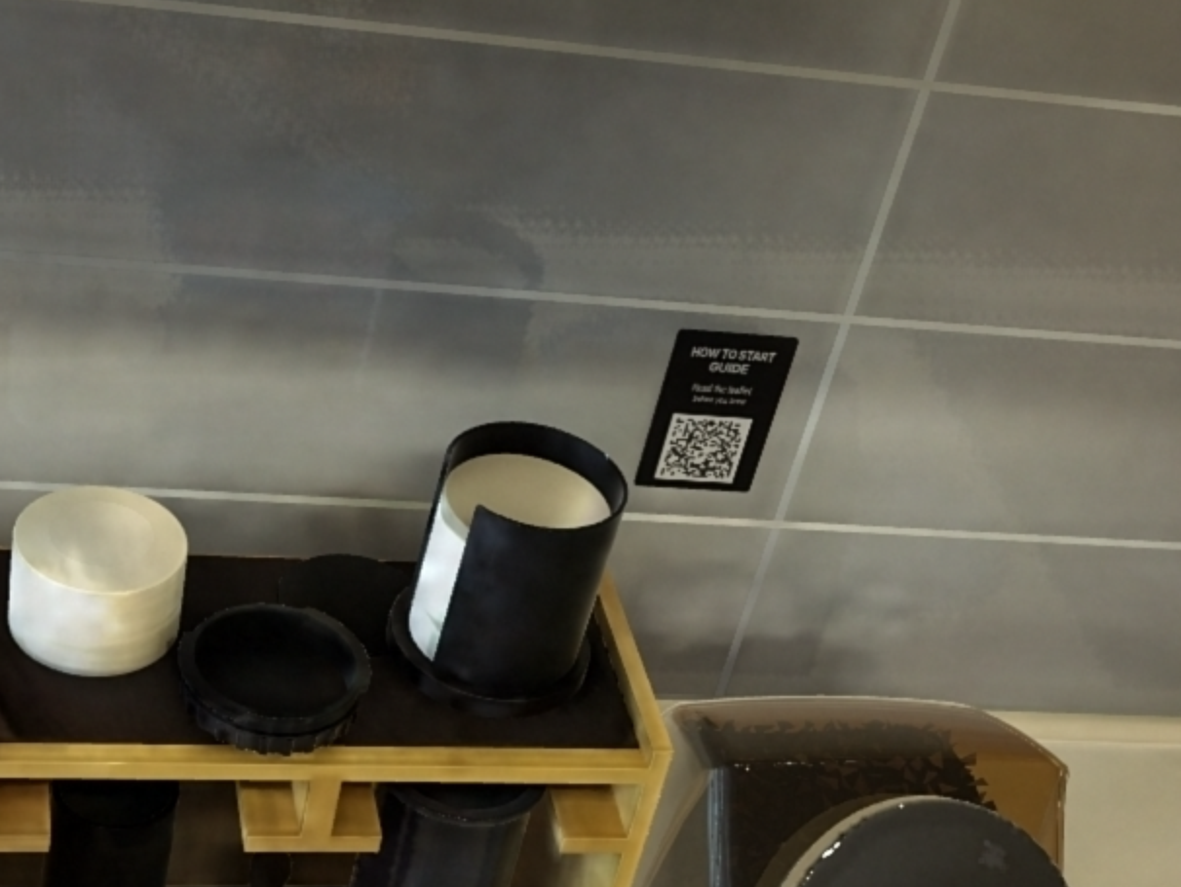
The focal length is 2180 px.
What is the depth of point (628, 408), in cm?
87.0
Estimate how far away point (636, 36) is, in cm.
77.3
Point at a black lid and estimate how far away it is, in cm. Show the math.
Location: (285, 673)
Endpoints: (179, 680), (370, 680)
Size in pixels = 370 - 179 = 191 px
Real size ≈ 6.8 cm
Distance = focal length * real size / size in pixels = 2180 * 6.8 / 191 = 77.6 cm
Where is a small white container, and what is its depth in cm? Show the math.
Location: (108, 611)
Endpoints: (93, 676), (102, 485)
Size in pixels = sqrt((102 - 93)^2 + (676 - 485)^2) = 191 px
Real size ≈ 7.1 cm
Distance = focal length * real size / size in pixels = 2180 * 7.1 / 191 = 81.0 cm
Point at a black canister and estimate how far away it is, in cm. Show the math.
Location: (484, 589)
Endpoints: (464, 711), (558, 428)
Size in pixels = sqrt((558 - 464)^2 + (711 - 428)^2) = 298 px
Real size ≈ 11.0 cm
Distance = focal length * real size / size in pixels = 2180 * 11.0 / 298 = 80.5 cm
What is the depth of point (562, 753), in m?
0.794
